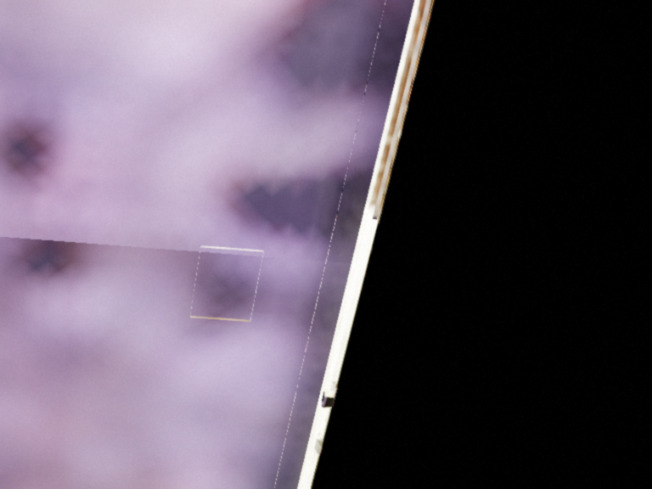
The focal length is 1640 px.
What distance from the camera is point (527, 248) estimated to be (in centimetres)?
190.9

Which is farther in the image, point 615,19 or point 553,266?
point 553,266

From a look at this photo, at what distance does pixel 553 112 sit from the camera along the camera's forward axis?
1771 millimetres

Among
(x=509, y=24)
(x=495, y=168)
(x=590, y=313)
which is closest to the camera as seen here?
(x=509, y=24)

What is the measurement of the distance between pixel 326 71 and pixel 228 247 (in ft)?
0.926

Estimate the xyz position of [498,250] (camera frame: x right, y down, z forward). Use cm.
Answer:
(20.1, 0.6, 190.8)

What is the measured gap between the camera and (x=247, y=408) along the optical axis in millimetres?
2154

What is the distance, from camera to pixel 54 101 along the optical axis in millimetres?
1785

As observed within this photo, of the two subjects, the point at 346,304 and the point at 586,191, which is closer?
the point at 586,191

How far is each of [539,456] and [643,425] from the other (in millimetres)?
142

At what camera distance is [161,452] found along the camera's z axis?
2.205 meters

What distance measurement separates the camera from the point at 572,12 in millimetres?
1681

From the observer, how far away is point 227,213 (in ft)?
6.278

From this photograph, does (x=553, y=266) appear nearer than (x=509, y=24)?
No

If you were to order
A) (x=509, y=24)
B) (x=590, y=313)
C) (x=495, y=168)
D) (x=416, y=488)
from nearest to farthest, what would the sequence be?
(x=509, y=24), (x=495, y=168), (x=590, y=313), (x=416, y=488)

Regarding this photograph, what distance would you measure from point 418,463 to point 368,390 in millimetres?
166

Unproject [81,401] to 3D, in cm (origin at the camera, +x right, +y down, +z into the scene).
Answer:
(-31.8, 20.4, 212.6)

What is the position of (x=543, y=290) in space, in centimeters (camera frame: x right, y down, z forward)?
(26.0, 5.5, 196.0)

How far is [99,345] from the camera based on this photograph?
2.054m

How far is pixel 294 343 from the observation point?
2073mm

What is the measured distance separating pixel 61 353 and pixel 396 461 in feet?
1.518

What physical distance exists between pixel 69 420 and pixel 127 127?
505 mm

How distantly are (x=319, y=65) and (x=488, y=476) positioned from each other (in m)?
0.698
